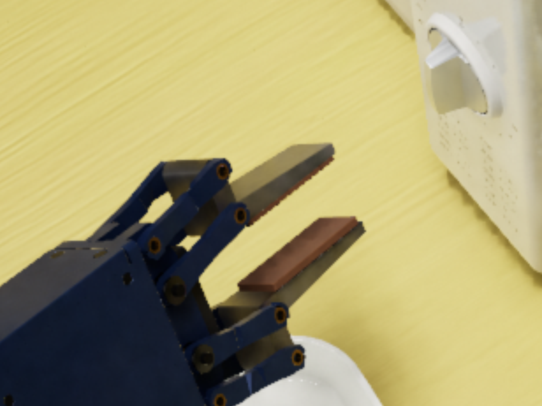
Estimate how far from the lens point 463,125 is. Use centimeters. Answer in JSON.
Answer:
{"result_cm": 105.5}
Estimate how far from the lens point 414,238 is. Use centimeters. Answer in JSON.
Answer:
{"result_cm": 112.4}
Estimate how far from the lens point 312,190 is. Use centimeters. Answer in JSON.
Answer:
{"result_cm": 114.2}
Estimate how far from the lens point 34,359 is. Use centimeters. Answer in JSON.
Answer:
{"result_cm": 86.9}
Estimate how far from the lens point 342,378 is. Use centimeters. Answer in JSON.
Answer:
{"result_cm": 107.8}
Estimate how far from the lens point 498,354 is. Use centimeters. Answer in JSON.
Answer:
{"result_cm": 109.1}
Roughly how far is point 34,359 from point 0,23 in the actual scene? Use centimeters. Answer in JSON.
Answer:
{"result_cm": 36.7}
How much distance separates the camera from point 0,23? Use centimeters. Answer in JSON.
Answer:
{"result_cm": 120.6}
